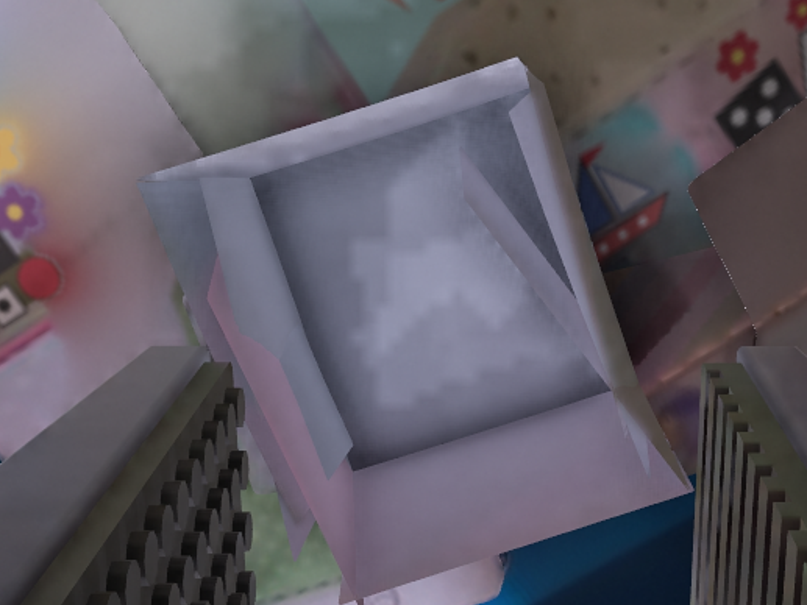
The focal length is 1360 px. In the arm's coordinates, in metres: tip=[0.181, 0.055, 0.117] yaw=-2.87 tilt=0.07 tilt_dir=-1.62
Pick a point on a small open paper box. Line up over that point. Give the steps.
Small open paper box: at (436, 379)
Going straight down, the gripper lands at: (471, 290)
Offset right in the image ≈ -0.005 m
Offset up in the image ≈ -0.015 m
Image right, in the arm's axes = (cos(yaw), sin(yaw)) = (cos(-2.87), sin(-2.87)) = (-0.963, -0.268)
Image up, in the arm's axes = (-sin(yaw), cos(yaw)) = (0.268, -0.963)
Move = offset right × image right + offset up × image up = -0.005 × (-0.963, -0.268) + (-0.015) × (0.268, -0.963) = (0.001, 0.016) m
Goal = tip + move = (0.181, 0.055) + (0.001, 0.016) = (0.182, 0.071) m
Length of the move = √(0.001² + 0.016²) = 0.016 m
Lined up before moving (within 0.02 m)? 0.016 < 0.02, so yes
